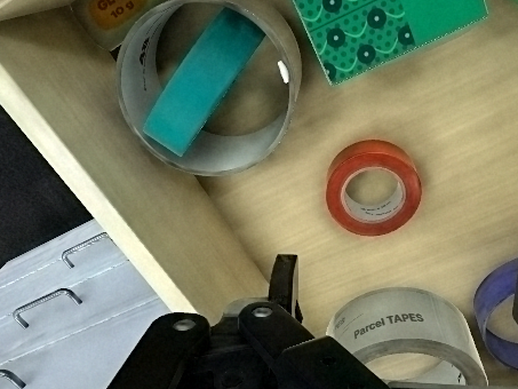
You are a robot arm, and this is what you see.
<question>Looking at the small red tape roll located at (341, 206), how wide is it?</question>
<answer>about 5.3 centimeters</answer>
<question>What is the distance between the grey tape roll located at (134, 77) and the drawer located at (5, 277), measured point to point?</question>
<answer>about 95.4 centimeters</answer>
